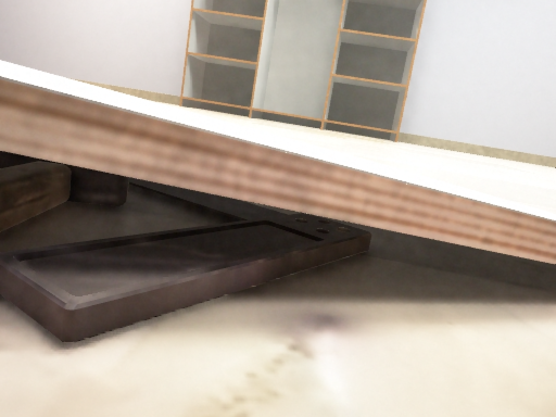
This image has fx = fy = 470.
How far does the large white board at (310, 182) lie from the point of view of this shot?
6.8 inches
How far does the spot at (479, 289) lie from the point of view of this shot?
9.6 inches
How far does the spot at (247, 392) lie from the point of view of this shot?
4.8 inches
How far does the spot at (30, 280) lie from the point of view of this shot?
5.5 inches
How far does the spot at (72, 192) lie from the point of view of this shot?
11.1 inches
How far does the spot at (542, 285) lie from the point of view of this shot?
10.8 inches
